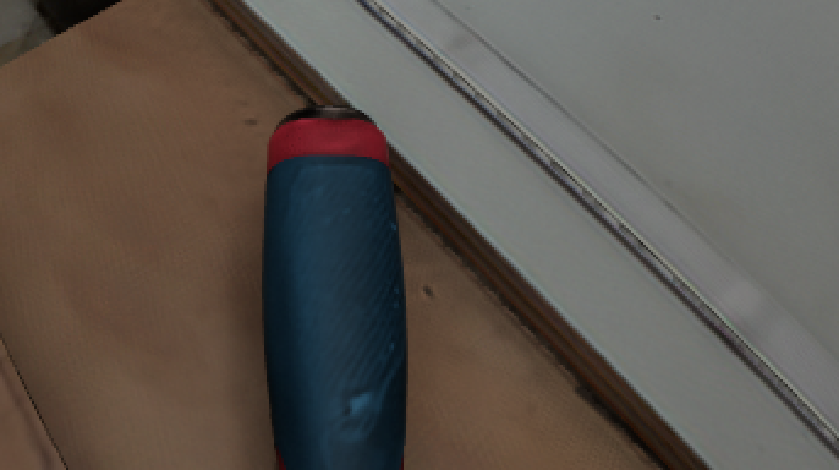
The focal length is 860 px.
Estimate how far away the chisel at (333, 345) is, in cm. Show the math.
Physical size ≈ 3.2 cm
Opposite edges: (264, 346), (408, 344)
Size in pixels = √((408 − 264)² + (346 − 344)²) = 144 px
Depth = focal length × physical size / size in pixels = 860 × 3.2 / 144 = 19.1 cm
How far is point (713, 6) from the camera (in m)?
0.291
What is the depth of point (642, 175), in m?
0.234
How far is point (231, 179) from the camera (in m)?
0.250
